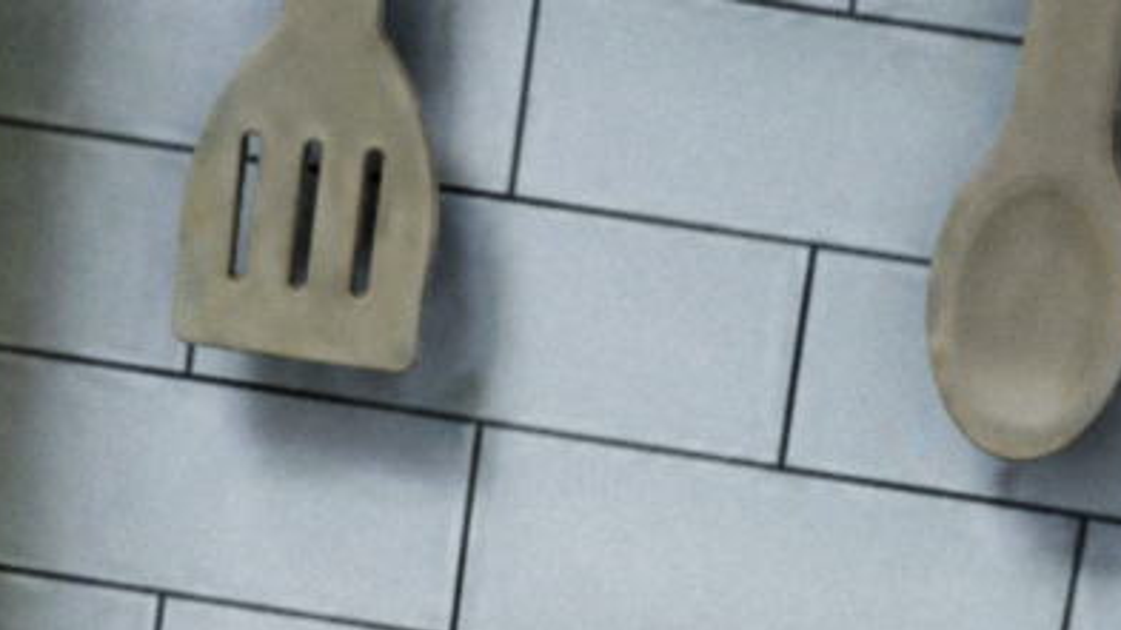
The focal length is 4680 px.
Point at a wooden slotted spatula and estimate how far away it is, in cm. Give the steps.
Location: (303, 66)
Endpoints: (191, 159), (438, 194)
Span in the image = √((438 - 191)² + (194 - 159)²) = 249 px
Real span ≈ 3.9 cm
Depth = focal length × real span / span in the image = 4680 × 3.9 / 249 = 73.3 cm
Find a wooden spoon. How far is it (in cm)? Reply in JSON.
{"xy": [1068, 312], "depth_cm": 72.7}
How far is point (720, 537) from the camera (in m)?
0.766
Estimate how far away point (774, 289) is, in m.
0.753
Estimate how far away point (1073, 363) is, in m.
0.728
